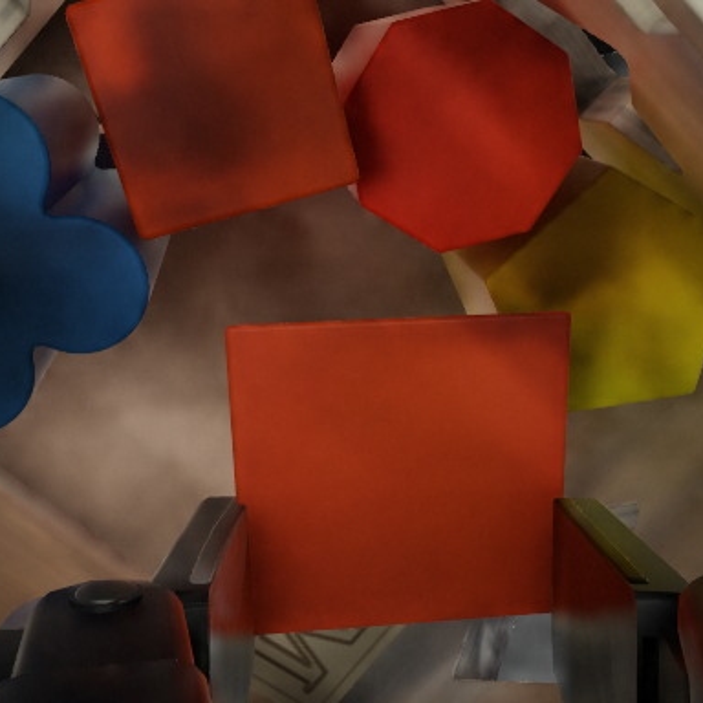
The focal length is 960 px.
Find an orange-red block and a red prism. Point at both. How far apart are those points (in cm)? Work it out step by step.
Orange-red block: pixel (352, 467), depth ≈ 11.3 cm
Red prism: pixel (440, 77), depth ≈ 12.9 cm
Gap in the image plane ≈ 5.2 cm
Depth gap = 12.9 - 11.3 = 1.6 cm
Distance = √(gap in the image plane² + depth gap²) = √(5.2² + 1.6²) = 5.4 cm
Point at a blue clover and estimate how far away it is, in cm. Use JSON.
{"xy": [21, 249], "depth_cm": 11.5}
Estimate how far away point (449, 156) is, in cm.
13.3
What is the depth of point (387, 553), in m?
0.117
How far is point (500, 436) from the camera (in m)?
0.113
